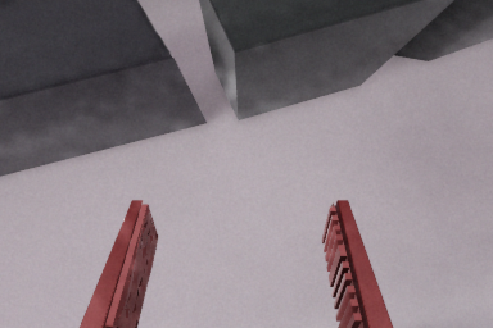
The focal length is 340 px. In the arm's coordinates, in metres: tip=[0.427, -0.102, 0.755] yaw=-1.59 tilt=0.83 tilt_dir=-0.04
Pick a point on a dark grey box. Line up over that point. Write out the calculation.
Dark grey box: at (55, 54)
Where the gripper would land: (242, 197)
Offset right in the image ≈ -0.230 m
Offset up in the image ≈ 0.182 m
Image right, in the arm's axes = (cos(yaw), sin(yaw)) = (cos(-1.59), sin(-1.59)) = (-0.019, -1.000)
Image up, in the arm's axes = (-sin(yaw), cos(yaw)) = (1.000, -0.019)
Move = offset right · image right + offset up · image up = -0.230 · (-0.019, -1.000) + 0.182 · (1.000, -0.019) = (0.186, 0.227) m
Target = tip + move = (0.427, -0.102) + (0.186, 0.227) = (0.613, 0.125) m
Distance to move = √(0.186² + 0.227²) = 0.293 m
Lined up already (within 0.02 m)? 0.293 ≥ 0.02, so no
